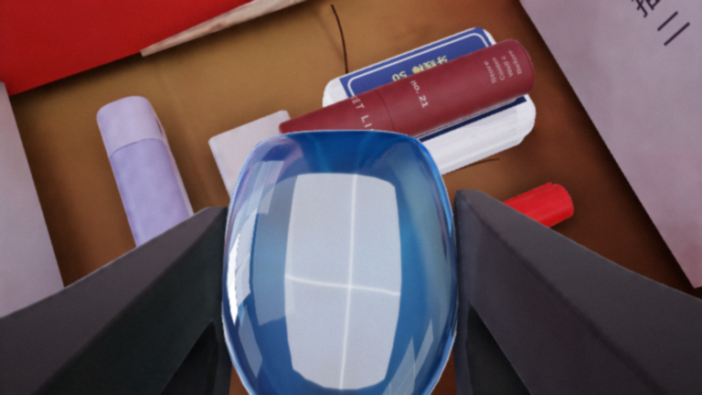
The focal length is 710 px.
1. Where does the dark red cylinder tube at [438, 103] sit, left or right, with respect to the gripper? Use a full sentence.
From the hand's current position, the dark red cylinder tube at [438, 103] is to the right.
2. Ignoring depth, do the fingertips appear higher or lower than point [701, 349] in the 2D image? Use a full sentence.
The fingertips are higher in the 2D image.
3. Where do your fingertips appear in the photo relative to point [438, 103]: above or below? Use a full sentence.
In the photo, the fingertips are below point [438, 103].
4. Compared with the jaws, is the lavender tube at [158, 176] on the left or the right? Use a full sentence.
Measured against the claw, the lavender tube at [158, 176] lies left.
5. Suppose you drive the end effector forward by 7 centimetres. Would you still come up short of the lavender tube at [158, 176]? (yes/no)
Yes.
